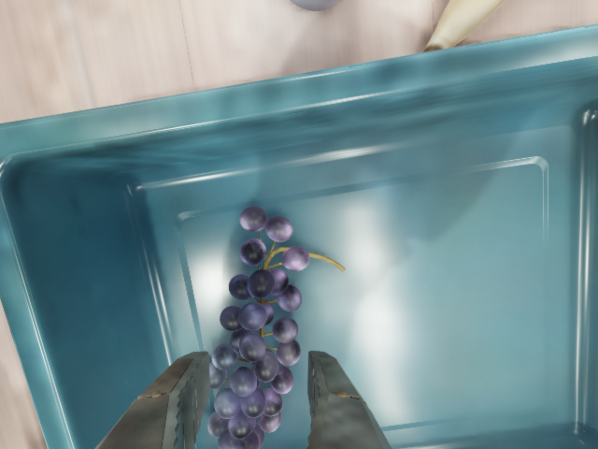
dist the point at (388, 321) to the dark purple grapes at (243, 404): 11 cm
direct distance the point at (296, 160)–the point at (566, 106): 16 cm
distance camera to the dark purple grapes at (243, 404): 17 cm
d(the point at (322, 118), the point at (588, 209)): 20 cm
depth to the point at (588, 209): 19 cm
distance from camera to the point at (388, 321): 20 cm
